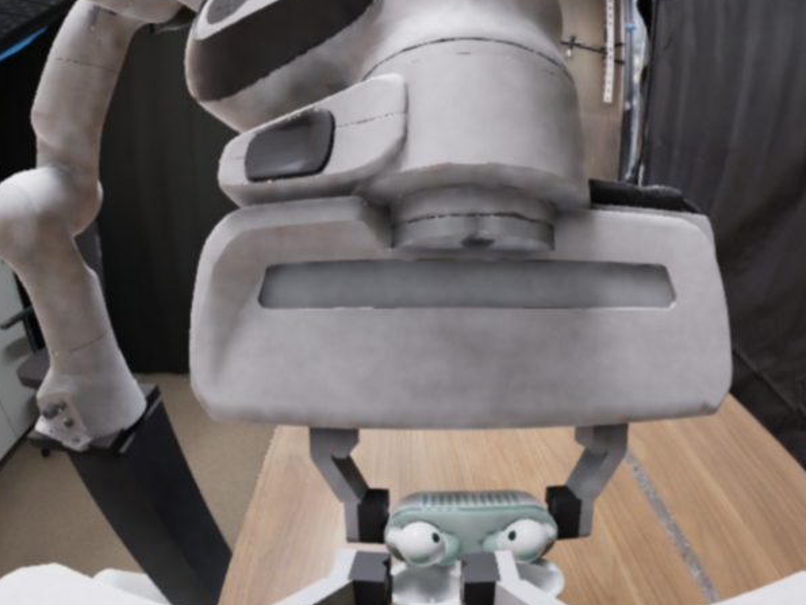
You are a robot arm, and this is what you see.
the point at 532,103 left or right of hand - right
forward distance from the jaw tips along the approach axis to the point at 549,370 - 2 centimeters
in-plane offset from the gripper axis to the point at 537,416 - 4 centimeters to the right and 4 centimeters up
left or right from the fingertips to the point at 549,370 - right
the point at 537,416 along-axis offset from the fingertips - 2 centimeters
